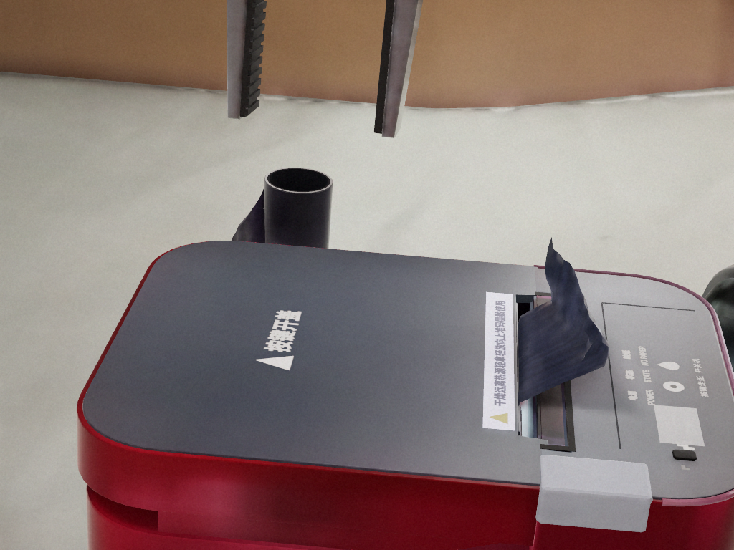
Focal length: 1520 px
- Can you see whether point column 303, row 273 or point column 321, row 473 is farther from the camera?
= point column 303, row 273
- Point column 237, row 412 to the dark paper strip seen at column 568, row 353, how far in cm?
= 8.5
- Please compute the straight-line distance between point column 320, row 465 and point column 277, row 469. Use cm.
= 1.0
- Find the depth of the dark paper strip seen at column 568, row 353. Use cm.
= 38.1
